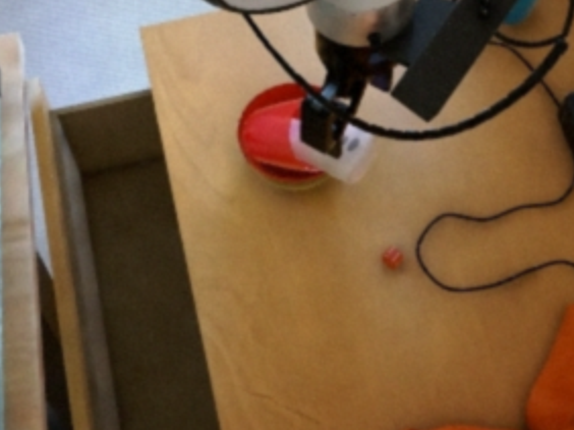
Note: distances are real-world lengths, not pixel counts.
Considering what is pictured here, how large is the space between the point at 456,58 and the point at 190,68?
1.536 ft

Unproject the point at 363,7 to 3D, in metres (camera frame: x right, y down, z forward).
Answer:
(0.057, -0.156, 0.867)

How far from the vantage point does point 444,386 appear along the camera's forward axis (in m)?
1.11

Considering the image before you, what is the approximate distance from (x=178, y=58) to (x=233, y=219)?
0.724 ft

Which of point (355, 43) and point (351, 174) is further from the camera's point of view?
point (351, 174)

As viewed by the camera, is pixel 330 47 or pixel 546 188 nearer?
pixel 330 47

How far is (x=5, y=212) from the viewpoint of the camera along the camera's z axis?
1259mm

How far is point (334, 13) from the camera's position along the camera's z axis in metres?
0.88

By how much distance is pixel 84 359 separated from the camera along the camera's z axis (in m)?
1.23

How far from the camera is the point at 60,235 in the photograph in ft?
4.14

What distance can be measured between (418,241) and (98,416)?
377mm

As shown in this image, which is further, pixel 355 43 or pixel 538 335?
pixel 538 335

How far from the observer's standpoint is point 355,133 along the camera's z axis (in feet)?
3.74

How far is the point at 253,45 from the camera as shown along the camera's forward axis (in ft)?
4.31

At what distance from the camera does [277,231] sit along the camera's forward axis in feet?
3.94

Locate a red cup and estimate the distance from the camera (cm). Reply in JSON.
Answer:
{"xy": [277, 149], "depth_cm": 115.2}

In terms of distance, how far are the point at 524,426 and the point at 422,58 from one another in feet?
1.28

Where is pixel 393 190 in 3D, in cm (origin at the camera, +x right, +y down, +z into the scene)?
(11.2, -2.6, 121.7)
